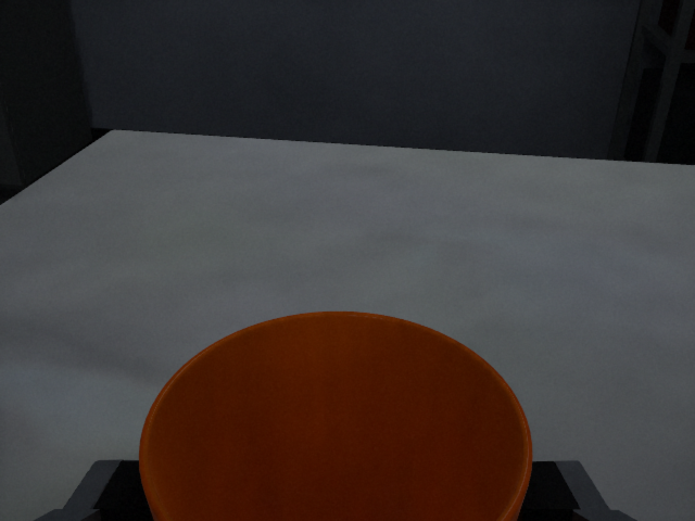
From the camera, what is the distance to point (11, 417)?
0.811 feet

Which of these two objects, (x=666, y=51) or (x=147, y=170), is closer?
(x=147, y=170)

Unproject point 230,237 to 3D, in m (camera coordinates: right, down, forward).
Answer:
(-0.067, -0.013, 0.374)

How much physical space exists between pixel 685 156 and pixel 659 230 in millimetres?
1664

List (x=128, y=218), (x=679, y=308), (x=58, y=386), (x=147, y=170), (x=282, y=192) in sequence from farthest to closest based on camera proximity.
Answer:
(x=147, y=170) → (x=282, y=192) → (x=128, y=218) → (x=679, y=308) → (x=58, y=386)

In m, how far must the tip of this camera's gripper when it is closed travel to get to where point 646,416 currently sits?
0.168

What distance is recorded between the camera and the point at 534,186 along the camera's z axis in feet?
1.440

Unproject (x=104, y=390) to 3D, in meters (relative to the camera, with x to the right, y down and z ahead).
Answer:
(-0.096, 0.051, 0.258)

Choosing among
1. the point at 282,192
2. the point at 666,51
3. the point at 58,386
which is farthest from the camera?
the point at 666,51

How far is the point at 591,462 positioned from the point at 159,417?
0.172m

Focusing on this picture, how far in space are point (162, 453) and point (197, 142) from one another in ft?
1.398

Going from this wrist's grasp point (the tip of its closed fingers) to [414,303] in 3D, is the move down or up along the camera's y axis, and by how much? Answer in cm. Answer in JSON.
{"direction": "up", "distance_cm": 2.4}

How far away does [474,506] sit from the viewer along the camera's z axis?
131mm

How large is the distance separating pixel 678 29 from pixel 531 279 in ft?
5.204

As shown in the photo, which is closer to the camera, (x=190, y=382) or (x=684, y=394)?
(x=190, y=382)

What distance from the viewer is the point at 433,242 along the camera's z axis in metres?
0.369

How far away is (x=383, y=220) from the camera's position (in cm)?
39.3

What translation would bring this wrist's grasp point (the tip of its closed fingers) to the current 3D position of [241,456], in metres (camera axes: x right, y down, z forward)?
(-0.021, -0.003, 0.012)

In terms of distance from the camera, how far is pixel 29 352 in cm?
27.8

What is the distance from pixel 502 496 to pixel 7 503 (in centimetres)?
17.4

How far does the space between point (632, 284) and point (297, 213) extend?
19.4 cm

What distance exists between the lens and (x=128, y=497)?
11.1 cm

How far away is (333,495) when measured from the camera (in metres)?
0.158

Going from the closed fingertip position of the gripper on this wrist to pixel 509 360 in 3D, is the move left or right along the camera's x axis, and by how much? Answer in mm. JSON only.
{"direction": "right", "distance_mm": 71}

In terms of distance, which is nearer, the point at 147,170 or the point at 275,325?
the point at 275,325

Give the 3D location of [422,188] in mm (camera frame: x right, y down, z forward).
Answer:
(50, -48, 435)

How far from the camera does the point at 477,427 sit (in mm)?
127
